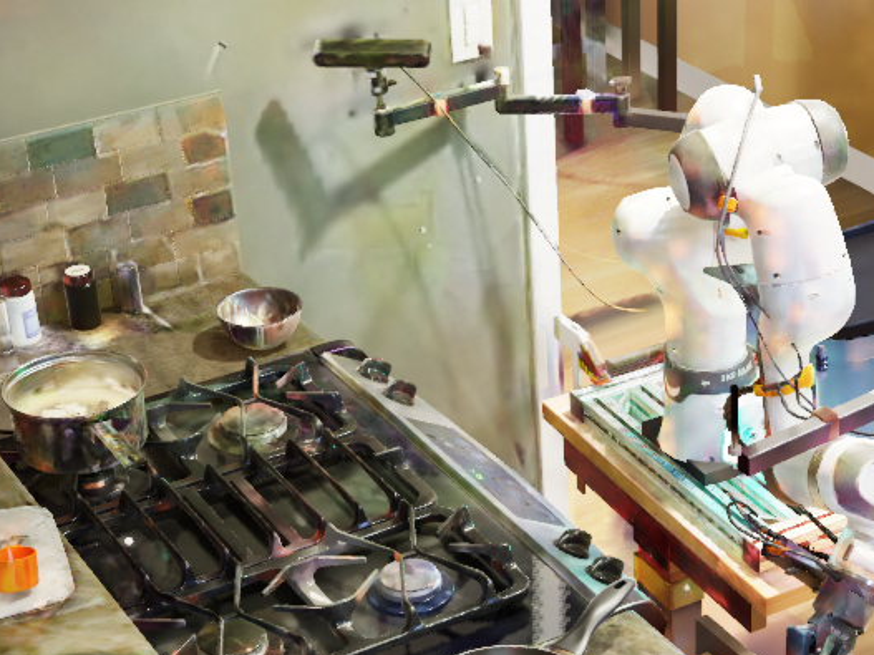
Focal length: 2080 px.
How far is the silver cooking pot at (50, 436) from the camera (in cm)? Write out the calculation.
Actual size ~ 16.5 cm
Edges: (10, 413), (145, 409)
Size in pixels = sqrt((145 - 10)**2 + (413 - 409)**2) = 135 px
Distance = focal length * actual size / size in pixels = 2080 * 16.5 / 135 = 254.2 cm
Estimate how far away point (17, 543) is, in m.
2.22
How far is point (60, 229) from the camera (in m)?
3.04
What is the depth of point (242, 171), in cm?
318.0
